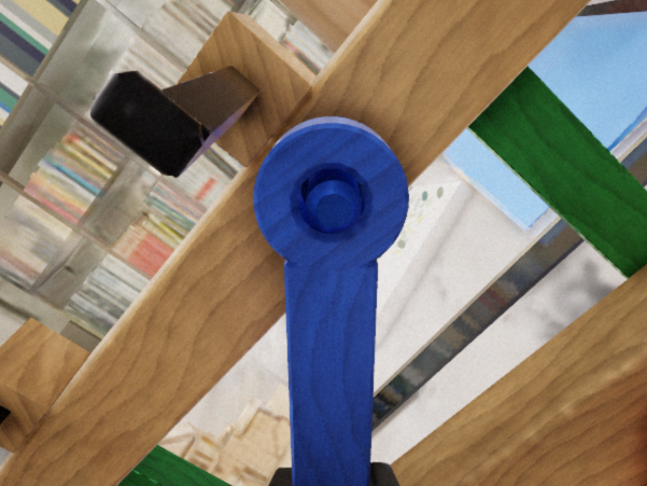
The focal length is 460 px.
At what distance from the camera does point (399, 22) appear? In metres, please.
Point (399, 22) sits about 0.071 metres away.
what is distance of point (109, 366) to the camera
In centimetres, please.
9.9 centimetres, roughly.
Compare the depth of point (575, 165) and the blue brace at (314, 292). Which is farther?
Point (575, 165), by depth.
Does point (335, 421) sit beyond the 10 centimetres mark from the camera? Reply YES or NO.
NO.
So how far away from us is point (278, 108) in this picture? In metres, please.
0.076 metres from the camera.
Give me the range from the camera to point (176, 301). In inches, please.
About 3.6 inches.
